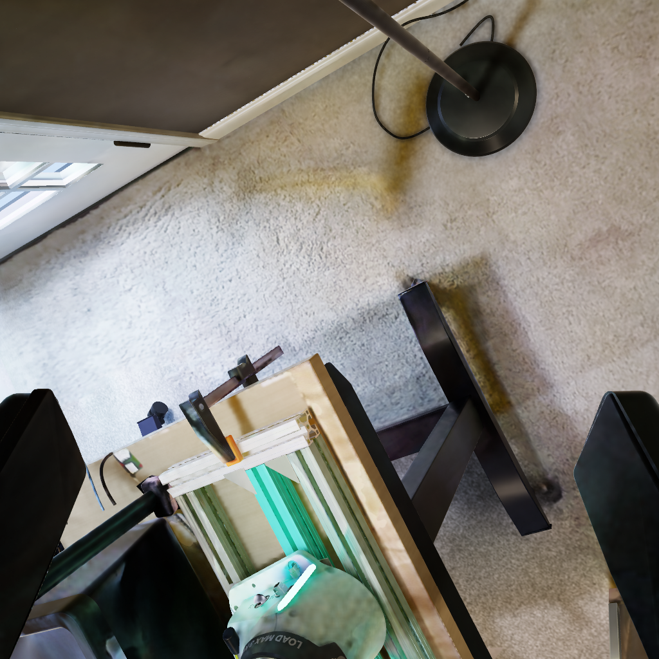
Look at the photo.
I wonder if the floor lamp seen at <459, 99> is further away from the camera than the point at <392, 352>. No
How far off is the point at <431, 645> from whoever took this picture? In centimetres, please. 74.2 cm
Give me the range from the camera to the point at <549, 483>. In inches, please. 53.2 in
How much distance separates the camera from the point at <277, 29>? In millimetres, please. 1036 mm
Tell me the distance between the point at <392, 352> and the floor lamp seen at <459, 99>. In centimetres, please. 58.8 cm
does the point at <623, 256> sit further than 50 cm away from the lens Yes
